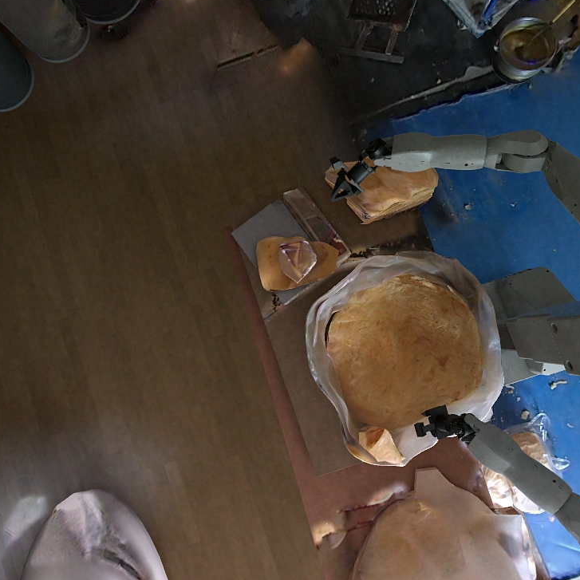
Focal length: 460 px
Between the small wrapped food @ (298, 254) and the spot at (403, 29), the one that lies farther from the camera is the spot at (403, 29).
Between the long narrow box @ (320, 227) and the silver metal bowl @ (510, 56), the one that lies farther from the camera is the silver metal bowl.
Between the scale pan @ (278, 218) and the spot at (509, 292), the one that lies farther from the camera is the spot at (509, 292).
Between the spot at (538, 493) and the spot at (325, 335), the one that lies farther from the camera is the spot at (325, 335).
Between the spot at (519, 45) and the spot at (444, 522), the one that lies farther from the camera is the spot at (519, 45).
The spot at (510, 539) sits 1.60 m from the camera.
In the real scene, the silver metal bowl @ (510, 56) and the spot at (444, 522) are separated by 2.43 m, point to point.
